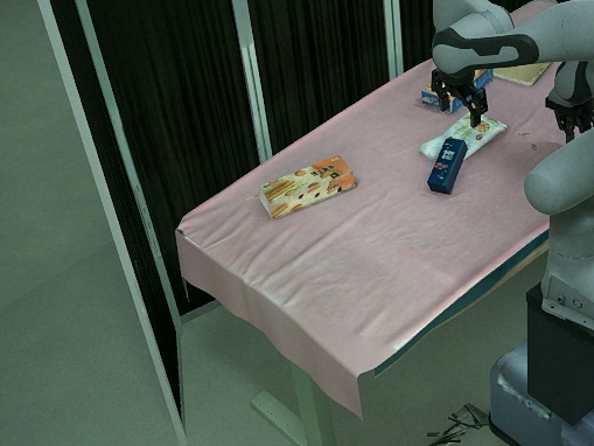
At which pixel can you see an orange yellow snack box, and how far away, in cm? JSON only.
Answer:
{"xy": [335, 179], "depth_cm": 280.4}

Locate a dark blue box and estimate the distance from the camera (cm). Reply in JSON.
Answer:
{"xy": [454, 148], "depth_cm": 282.5}

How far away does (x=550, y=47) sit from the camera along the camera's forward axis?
2.022m

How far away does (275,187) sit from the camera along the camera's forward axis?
2807 mm

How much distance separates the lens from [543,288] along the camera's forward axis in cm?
242.9

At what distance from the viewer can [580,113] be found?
2.676 metres

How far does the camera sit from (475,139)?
9.457 ft

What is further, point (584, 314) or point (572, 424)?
point (572, 424)

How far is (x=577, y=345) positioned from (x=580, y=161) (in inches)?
19.54

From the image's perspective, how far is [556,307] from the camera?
7.868 ft

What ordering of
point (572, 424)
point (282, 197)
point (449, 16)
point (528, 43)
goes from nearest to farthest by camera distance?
point (528, 43) < point (449, 16) < point (572, 424) < point (282, 197)

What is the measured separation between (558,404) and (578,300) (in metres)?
0.360

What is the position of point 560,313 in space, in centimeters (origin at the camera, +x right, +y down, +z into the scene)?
(56.3, 19.3, 238.1)

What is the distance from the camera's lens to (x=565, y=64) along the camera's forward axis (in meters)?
2.534

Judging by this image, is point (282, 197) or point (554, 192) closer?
point (554, 192)

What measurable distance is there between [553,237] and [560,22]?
0.510 m

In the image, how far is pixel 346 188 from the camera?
2.839 meters

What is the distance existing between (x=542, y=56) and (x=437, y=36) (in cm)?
23.5

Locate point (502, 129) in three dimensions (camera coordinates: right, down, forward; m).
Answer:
(0.538, -0.246, 2.920)
